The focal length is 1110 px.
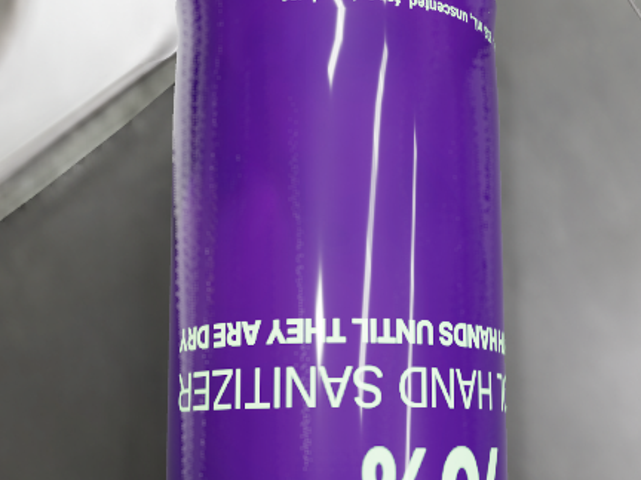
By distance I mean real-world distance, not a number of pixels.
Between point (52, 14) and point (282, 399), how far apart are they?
97 millimetres

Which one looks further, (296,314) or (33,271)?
(33,271)

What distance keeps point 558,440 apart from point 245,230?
0.093m

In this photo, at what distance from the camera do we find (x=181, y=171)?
0.501 feet

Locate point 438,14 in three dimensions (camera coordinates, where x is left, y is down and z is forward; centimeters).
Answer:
(-1.6, -3.0, 14.8)

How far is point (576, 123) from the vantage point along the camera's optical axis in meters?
0.203

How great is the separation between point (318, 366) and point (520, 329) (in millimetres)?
80

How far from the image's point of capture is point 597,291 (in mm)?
204

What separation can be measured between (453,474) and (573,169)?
0.277ft

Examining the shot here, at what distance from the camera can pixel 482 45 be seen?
0.506 ft

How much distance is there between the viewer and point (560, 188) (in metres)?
0.204

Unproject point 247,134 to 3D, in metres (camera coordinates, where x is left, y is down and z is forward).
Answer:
(0.009, -0.013, 0.143)

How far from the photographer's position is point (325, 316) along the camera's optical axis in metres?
0.136

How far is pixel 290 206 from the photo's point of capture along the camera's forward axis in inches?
5.48

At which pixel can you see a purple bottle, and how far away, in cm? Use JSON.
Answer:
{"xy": [396, 125], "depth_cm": 14.1}

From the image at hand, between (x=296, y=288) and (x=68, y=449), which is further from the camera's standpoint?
(x=68, y=449)

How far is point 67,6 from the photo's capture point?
7.83 inches
